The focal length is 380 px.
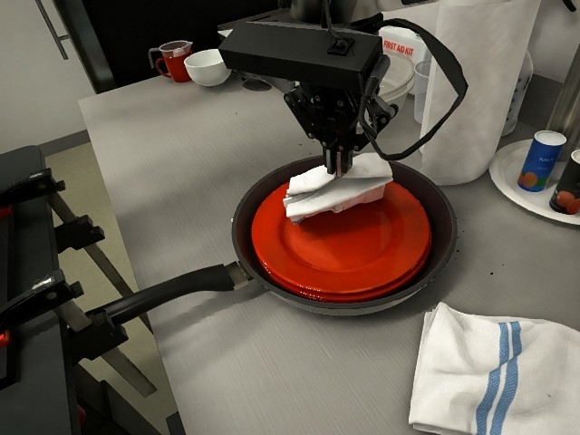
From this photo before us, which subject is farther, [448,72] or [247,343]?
[247,343]

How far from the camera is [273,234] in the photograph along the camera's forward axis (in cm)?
55.7

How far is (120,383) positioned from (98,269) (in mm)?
662

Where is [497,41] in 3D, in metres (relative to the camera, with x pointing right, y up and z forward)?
(0.267, 0.228, 0.484)

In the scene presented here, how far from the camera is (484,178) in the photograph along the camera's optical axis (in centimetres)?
64.9

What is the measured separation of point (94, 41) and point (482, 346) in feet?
4.022

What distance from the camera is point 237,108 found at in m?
0.948

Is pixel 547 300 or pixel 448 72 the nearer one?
pixel 448 72

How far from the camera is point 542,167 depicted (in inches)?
22.56

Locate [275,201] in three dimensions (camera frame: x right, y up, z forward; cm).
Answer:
(-2.3, 2.6, 60.8)

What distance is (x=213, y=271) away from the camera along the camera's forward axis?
482 millimetres

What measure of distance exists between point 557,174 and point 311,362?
0.506 m

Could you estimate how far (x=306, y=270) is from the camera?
19.67 inches

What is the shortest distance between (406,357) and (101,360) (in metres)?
1.448

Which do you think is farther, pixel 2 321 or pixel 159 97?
pixel 159 97

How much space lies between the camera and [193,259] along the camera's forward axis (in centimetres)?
58.2

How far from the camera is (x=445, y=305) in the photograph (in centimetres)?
44.3
